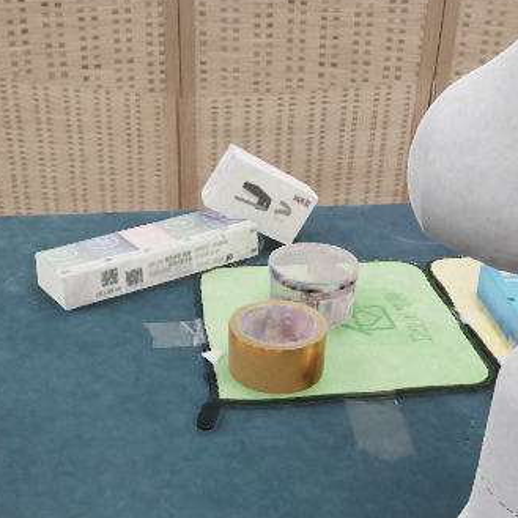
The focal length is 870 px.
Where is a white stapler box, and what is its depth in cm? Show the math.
Pixel: (244, 180)
Edge pixels: (212, 171), (304, 221)
Apparent size = √((304 − 212)² + (221 − 171)²) = 105 px
True size ≈ 13.7 cm
Distance from the camera = focal length × true size / apparent size = 870 × 13.7 / 105 = 113.5 cm
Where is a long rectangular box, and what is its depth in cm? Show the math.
Pixel: (111, 263)
Edge pixels: (39, 284), (256, 227)
Apparent size = √((256 − 39)² + (284 − 227)²) = 224 px
True size ≈ 28.3 cm
Distance from the camera = focal length × true size / apparent size = 870 × 28.3 / 224 = 109.9 cm
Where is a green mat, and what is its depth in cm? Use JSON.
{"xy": [381, 328], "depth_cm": 99.1}
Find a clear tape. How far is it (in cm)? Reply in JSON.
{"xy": [381, 436], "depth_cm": 82.7}
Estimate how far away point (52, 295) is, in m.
1.022
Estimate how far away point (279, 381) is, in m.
0.863
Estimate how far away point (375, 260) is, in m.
1.138
